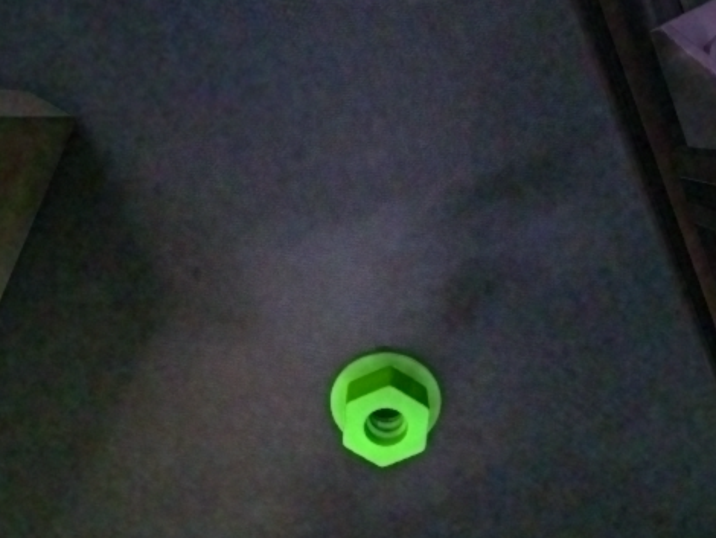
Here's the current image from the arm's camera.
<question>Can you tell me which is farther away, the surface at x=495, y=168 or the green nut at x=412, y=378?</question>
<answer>The green nut at x=412, y=378.</answer>
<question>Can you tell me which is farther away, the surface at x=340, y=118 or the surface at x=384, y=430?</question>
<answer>The surface at x=384, y=430.</answer>
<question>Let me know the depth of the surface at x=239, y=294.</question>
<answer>13.2 centimeters.</answer>
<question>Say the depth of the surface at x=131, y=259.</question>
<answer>13.0 centimeters.</answer>
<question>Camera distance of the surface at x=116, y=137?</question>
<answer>11.8 centimeters.</answer>
